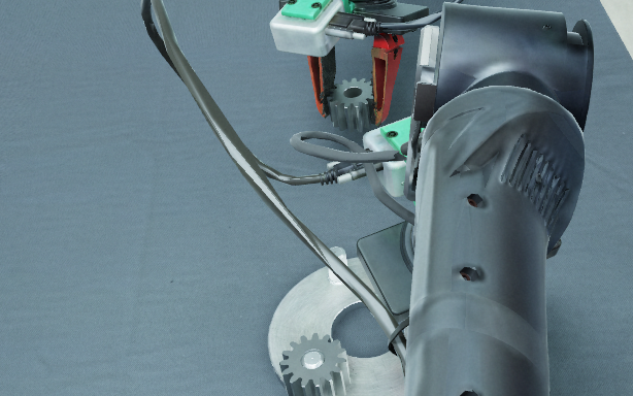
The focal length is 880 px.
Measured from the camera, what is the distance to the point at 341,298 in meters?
0.62

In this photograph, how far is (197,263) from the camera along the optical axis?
0.68m

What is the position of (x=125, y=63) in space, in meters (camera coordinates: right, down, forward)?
(-0.192, -0.136, 0.909)

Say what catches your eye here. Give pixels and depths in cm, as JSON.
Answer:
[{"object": "steel gear", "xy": [328, 385], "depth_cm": 54.0}]

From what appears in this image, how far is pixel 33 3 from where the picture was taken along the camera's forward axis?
103.1 cm

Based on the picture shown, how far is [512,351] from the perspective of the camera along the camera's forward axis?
0.861 feet

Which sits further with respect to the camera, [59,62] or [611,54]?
[59,62]

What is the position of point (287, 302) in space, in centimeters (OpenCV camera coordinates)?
(-2.0, 7.4, 62.4)

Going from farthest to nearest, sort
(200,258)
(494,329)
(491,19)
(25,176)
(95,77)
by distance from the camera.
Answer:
(95,77) > (25,176) > (200,258) > (491,19) > (494,329)

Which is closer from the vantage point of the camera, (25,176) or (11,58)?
(25,176)

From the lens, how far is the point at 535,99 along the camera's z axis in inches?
12.24

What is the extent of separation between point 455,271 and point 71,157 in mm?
590

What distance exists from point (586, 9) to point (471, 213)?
65.5 cm

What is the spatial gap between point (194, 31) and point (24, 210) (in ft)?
0.94

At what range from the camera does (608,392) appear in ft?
1.77

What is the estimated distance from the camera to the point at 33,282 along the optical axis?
0.69 meters

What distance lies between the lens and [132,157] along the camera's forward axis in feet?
2.59

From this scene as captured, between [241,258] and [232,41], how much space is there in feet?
1.04
